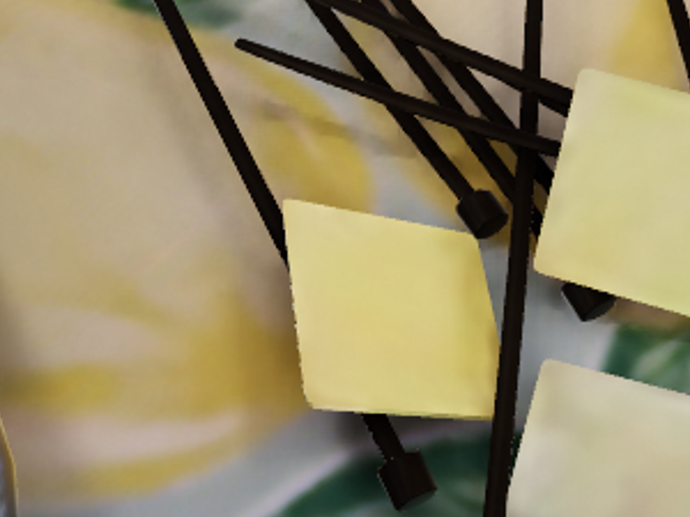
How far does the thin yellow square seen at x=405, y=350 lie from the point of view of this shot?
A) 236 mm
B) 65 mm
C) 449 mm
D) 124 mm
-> D
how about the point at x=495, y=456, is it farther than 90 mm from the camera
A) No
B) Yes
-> B
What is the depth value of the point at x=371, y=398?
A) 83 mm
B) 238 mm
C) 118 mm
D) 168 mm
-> C
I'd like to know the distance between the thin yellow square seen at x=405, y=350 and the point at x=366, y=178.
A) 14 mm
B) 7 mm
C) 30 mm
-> C
